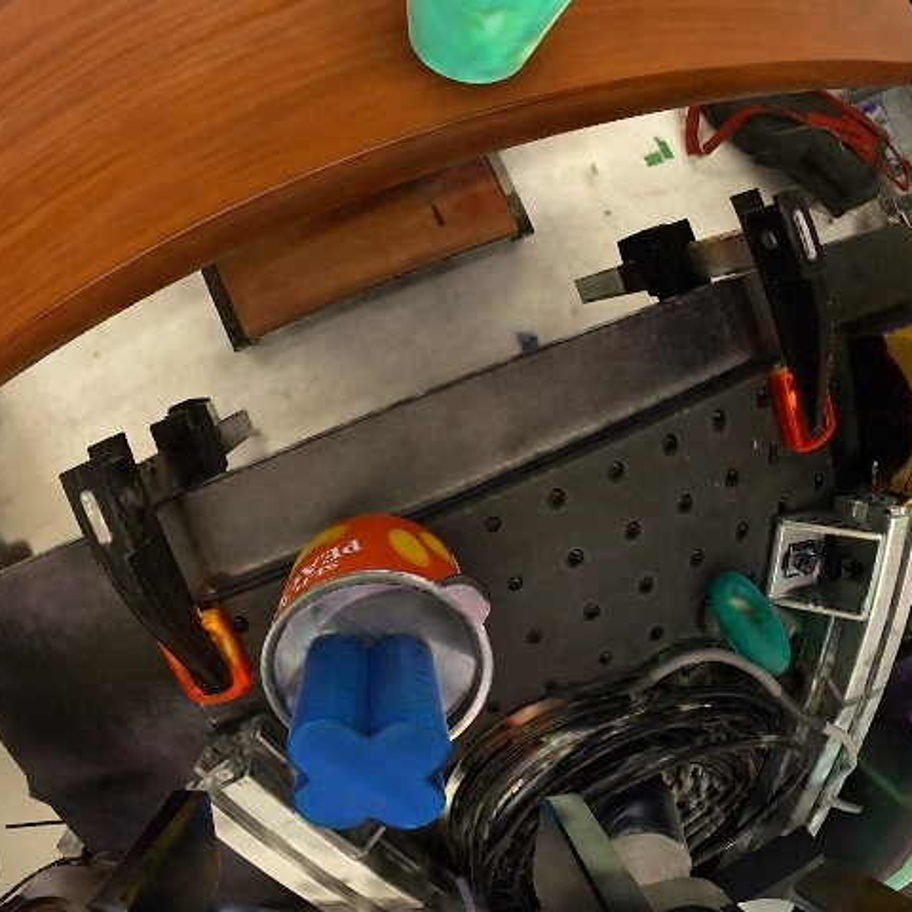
find the forward offset of the coiled black cable @ [536, 753] from the fingertips along the tool axis
No need to be exact.
10 centimeters
How far sideways must you move the gripper to be aligned with the coiled black cable @ [536, 753]? No need to be exact.
right by 6 centimeters
What is the depth gap between the gripper fingertips and the blue flower-shaped block, along the approach direction only? No need to be exact.
2 centimeters
How far do I need to slide sideways to line up with the spot at pixel [143, 544]? No need to be exact.
left by 8 centimeters
Approach-axis distance from fingertips to the spot at pixel [189, 734], please. No need to be exact.
14 centimeters
